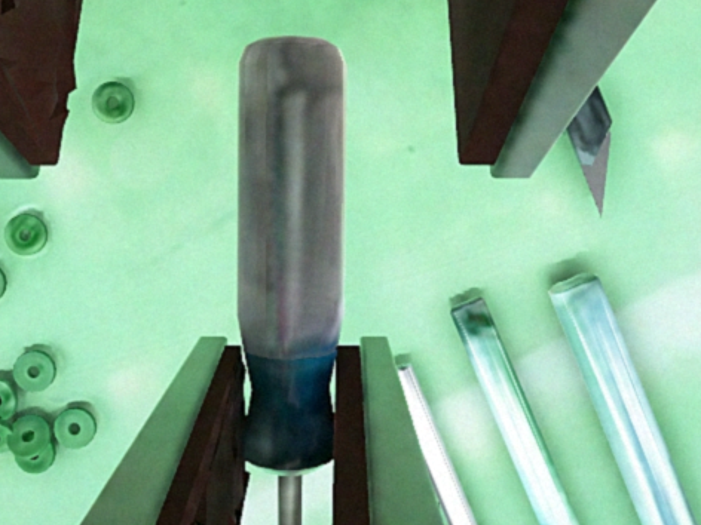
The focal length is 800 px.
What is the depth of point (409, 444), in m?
0.074
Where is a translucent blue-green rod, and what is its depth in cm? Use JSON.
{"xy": [533, 466], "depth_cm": 19.2}
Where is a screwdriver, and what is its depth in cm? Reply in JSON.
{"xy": [288, 309], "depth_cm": 9.0}
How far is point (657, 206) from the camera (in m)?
0.195
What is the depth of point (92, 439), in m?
0.197
